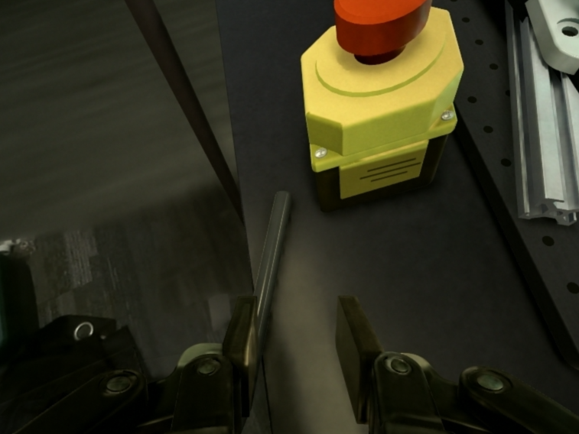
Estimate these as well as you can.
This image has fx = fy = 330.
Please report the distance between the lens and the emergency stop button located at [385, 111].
About 151 mm from the camera.

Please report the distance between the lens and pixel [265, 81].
About 265 mm from the camera.

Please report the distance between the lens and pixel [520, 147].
About 192 mm from the camera.

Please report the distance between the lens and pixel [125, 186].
About 1224 mm from the camera.

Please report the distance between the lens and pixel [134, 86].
About 1431 mm from the camera.

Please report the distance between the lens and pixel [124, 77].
About 1459 mm from the camera.

